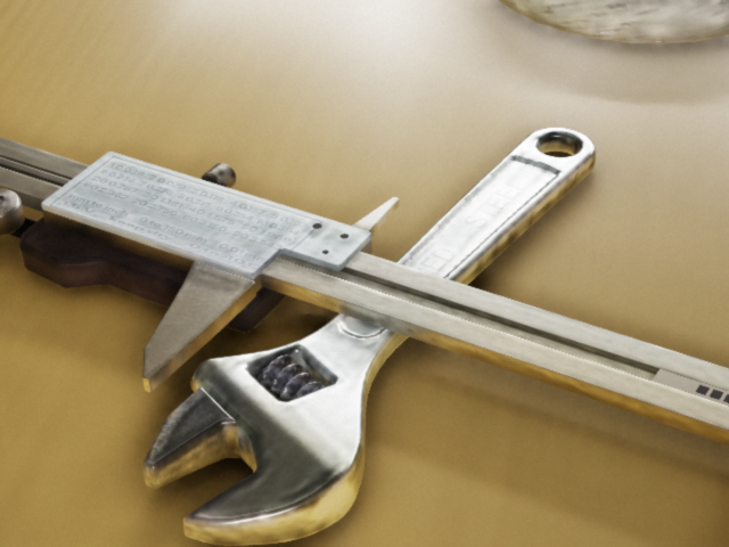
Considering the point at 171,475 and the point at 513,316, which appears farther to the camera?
the point at 513,316

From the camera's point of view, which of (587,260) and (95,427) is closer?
(95,427)

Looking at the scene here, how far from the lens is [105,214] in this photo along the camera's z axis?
325mm

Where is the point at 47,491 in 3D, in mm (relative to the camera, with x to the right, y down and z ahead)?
(-57, 40, 277)

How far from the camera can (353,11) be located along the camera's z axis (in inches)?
16.69

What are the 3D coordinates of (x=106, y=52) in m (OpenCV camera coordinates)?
(-0.069, -0.059, 0.411)

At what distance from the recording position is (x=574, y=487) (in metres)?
0.272

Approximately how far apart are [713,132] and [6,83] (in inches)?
7.13

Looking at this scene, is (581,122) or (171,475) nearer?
(171,475)

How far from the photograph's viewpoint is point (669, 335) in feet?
1.001

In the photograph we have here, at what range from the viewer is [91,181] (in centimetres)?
33.6

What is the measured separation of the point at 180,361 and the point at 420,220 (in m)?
0.075

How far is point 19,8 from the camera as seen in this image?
43.5 cm

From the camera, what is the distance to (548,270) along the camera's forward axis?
324 millimetres

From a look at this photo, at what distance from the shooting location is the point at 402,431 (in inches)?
11.27

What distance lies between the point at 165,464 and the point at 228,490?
0.049 ft

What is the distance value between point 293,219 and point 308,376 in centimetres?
4.7

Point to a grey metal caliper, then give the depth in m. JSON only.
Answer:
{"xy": [148, 227], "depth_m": 0.321}
